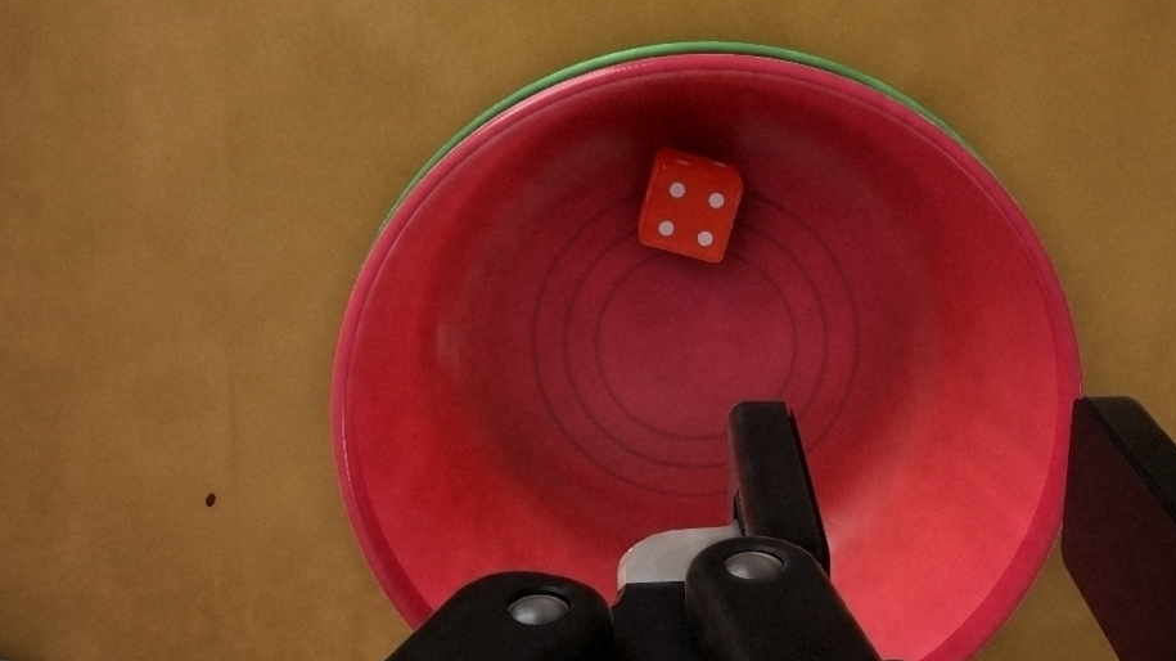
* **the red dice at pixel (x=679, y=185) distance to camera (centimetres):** 24.2
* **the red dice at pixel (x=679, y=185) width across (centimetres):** 1.7
